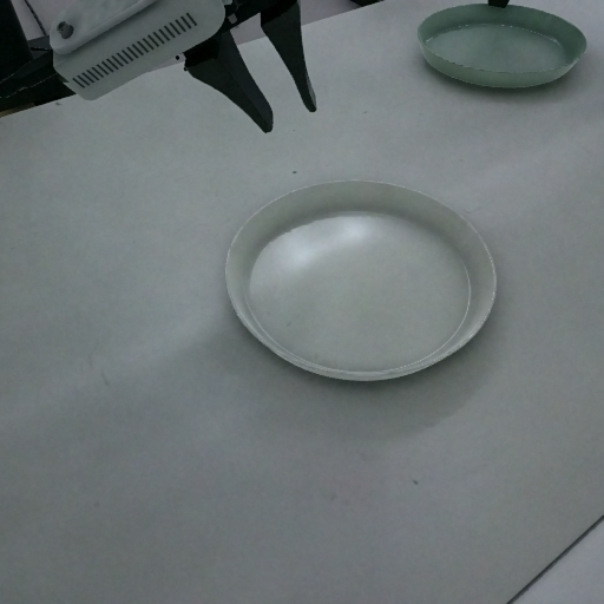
The estimated depth of the off-white shallow dish near (303, 269) from the camera is 0.37 m.
The picture puts the spot at (56, 60) at a depth of 0.24 m.
The straight-line distance between the off-white shallow dish near (303, 269) and the green shallow dish near (547, 50) is 0.45 m.
